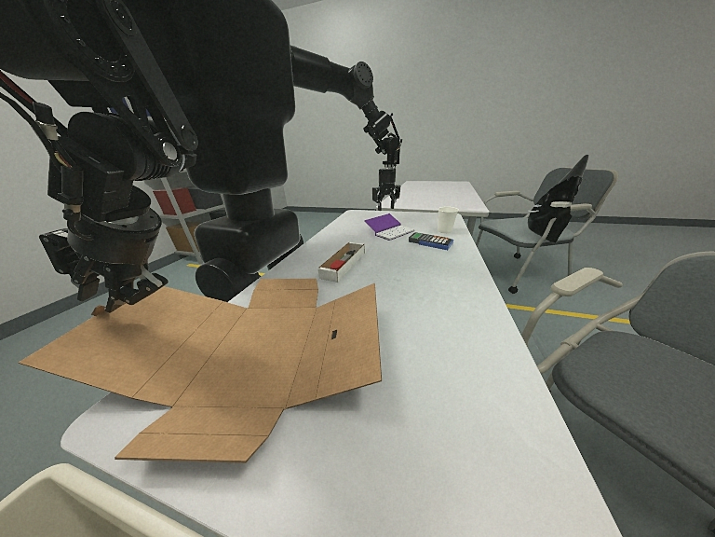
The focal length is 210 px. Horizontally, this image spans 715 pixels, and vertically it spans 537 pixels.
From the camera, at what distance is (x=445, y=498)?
203 mm

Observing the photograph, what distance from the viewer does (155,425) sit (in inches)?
9.91

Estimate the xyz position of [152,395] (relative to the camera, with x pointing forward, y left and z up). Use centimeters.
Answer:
(28.7, 27.8, -17.2)

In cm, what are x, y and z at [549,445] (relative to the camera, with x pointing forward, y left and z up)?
(23.6, -21.4, -19.7)

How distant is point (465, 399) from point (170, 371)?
426 mm

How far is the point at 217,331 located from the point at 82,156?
0.30 metres

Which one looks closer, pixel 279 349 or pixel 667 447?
pixel 279 349

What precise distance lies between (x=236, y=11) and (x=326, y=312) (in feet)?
1.85

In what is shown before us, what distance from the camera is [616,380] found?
58.8cm

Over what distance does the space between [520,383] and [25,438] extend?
74.21 inches

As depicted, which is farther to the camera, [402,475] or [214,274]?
[214,274]

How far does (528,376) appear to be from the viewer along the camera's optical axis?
308 millimetres

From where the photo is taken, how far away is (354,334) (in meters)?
0.33

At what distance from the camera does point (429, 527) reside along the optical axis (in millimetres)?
188

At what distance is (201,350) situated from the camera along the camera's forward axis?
0.36 m

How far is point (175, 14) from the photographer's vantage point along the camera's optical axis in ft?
1.01

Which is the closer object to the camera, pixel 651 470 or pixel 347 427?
pixel 347 427
